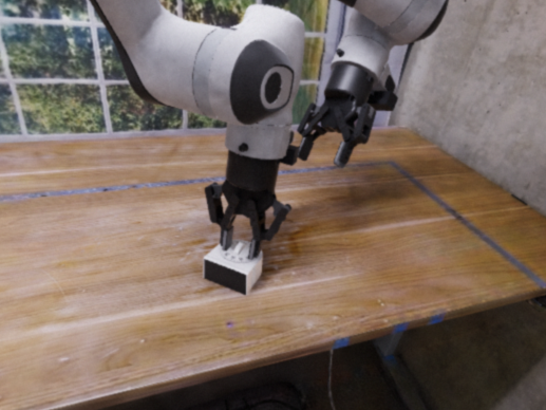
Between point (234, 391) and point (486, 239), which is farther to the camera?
point (234, 391)

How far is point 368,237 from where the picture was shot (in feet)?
2.35

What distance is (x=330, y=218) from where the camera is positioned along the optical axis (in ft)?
2.49

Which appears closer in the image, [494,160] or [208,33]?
[208,33]

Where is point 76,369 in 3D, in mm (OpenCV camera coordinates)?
(-241, 202, 446)

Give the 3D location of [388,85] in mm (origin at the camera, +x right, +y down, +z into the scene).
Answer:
(202, -210, 630)

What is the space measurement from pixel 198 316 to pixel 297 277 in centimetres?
17.6

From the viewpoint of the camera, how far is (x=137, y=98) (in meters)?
0.96

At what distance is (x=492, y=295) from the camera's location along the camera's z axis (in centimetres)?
61.1

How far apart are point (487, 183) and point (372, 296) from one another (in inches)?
23.31

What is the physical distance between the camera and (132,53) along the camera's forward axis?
0.38m

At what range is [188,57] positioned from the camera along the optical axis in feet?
1.19

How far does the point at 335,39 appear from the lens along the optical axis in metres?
1.04

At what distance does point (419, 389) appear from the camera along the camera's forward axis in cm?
131.5

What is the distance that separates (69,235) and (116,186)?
0.17 metres

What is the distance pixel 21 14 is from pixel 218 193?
68.3 centimetres

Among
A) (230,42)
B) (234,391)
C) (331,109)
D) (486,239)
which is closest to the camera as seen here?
(230,42)

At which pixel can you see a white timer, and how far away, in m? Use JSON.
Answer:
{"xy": [244, 275], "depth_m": 0.543}
